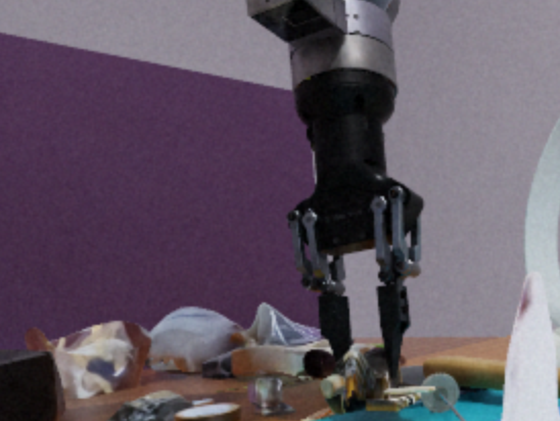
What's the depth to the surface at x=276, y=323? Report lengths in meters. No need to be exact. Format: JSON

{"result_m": 0.71}

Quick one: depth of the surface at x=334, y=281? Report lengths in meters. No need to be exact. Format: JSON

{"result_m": 0.43}

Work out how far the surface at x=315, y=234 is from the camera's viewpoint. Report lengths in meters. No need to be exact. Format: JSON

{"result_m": 0.42}

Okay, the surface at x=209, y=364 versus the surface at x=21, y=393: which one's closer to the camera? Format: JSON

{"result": "surface at x=21, y=393"}

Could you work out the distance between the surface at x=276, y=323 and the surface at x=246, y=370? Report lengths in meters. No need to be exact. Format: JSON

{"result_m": 0.06}

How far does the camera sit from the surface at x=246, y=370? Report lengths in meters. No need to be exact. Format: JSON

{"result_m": 0.71}

